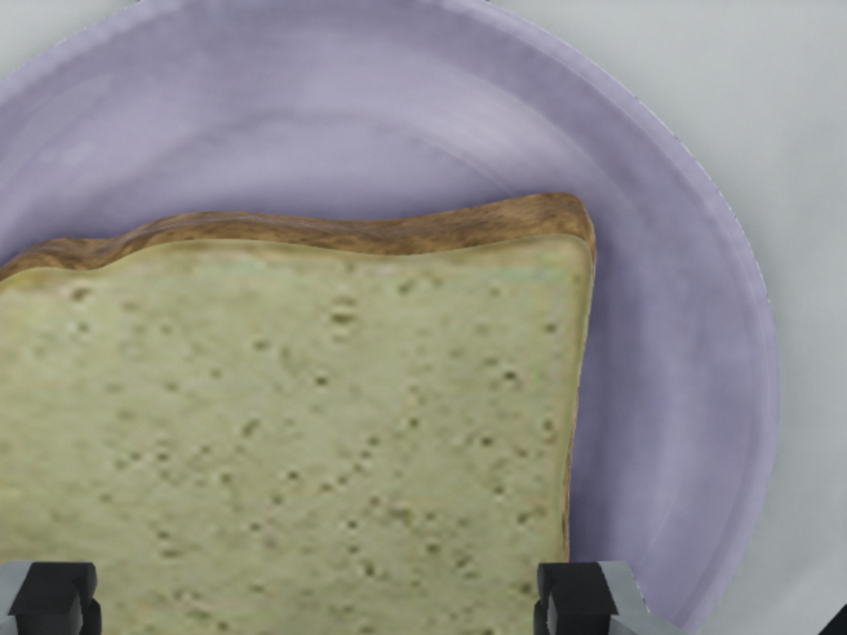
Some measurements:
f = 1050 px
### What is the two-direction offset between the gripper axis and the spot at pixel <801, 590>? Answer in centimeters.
right: 12.5, down: 5.7

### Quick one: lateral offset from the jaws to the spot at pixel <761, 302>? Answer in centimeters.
right: 8.8

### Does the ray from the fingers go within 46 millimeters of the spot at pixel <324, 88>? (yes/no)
No.

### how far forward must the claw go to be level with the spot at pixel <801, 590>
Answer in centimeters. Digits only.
8.0

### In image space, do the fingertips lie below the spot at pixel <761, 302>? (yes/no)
Yes.

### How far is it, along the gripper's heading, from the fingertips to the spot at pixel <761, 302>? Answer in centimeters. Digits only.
4.6

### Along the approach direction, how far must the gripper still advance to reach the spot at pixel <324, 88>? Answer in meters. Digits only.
0.069

